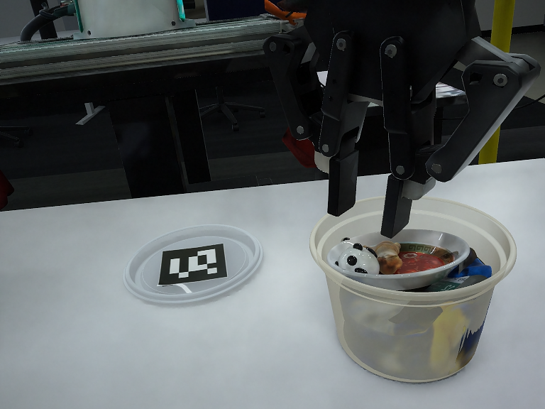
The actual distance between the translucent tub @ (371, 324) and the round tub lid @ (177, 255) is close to 8 inches.
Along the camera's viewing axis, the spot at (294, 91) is 10 inches out.
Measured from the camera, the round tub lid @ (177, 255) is 16 inches away.
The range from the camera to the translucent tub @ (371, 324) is 10 inches.
